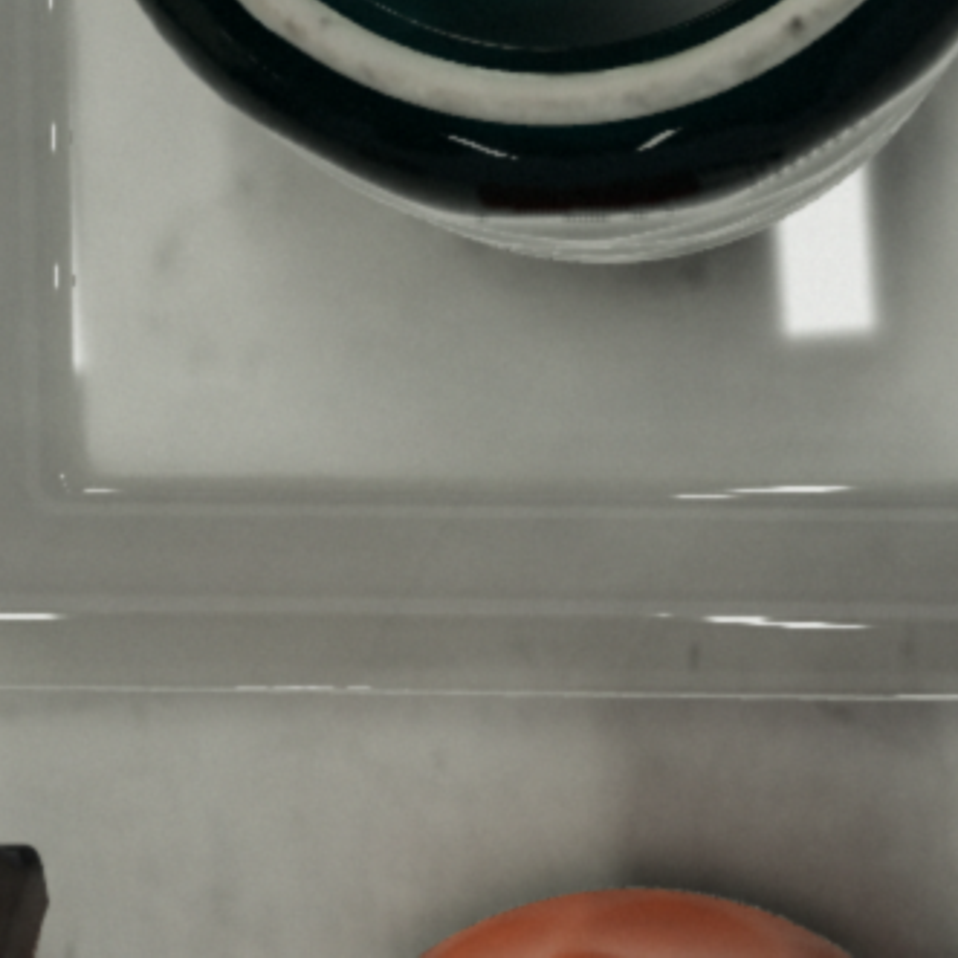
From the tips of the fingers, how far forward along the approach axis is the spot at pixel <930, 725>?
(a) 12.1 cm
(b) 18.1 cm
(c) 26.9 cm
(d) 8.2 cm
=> d
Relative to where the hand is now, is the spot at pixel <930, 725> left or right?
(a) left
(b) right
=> b
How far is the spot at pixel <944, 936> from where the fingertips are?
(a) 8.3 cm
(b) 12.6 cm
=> b
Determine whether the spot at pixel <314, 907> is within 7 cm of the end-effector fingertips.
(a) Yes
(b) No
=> b
